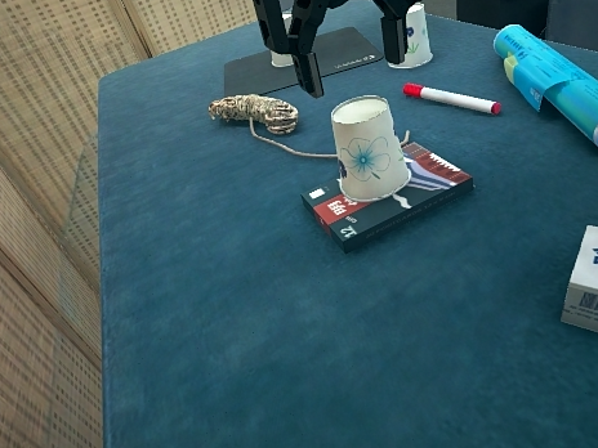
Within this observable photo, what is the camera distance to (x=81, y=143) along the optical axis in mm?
1322

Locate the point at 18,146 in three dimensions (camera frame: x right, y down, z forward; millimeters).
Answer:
(-788, -220, 1236)

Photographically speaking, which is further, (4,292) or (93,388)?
(93,388)

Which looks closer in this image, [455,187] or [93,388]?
[455,187]

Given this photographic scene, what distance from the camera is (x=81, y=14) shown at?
46.39 inches

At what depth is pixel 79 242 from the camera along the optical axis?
145.1 centimetres

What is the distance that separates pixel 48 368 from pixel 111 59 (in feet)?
2.835

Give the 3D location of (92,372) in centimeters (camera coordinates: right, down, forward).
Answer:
(-48.5, 35.0, 102.8)

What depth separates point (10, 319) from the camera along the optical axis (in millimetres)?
789

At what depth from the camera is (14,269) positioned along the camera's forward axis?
869mm

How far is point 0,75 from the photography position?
114.9cm

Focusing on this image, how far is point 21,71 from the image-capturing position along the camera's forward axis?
1.167 metres

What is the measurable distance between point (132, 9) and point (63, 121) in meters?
0.376

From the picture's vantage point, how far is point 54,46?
118.0 cm

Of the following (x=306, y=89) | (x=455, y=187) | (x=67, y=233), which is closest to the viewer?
(x=306, y=89)

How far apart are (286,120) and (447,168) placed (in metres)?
0.252

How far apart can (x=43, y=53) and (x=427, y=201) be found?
119.6cm

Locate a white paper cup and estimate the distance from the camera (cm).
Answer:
[385,171], 40.6 cm

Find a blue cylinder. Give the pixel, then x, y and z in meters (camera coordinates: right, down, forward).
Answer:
(521, 50), at (0.286, -0.222, 0.545)
